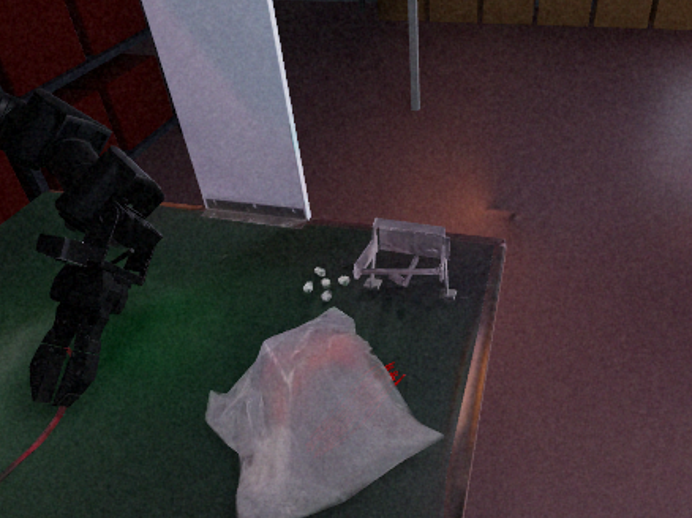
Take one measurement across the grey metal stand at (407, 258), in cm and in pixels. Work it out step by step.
Real span ≈ 10.1 cm
Endpoints: (404, 285), (413, 222)
Apparent span = √((413 − 404)² + (285 − 222)²) = 64 px
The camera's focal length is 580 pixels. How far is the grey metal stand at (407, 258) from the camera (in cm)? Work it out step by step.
Depth = focal length × real span ÷ apparent span = 580 × 10.1 ÷ 64 = 91.5 cm
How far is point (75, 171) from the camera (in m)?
0.894
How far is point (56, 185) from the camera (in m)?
2.413
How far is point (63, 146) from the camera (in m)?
0.973
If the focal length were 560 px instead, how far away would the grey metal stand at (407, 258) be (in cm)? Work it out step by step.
Depth = focal length × real span ÷ apparent span = 560 × 10.1 ÷ 64 = 88.4 cm
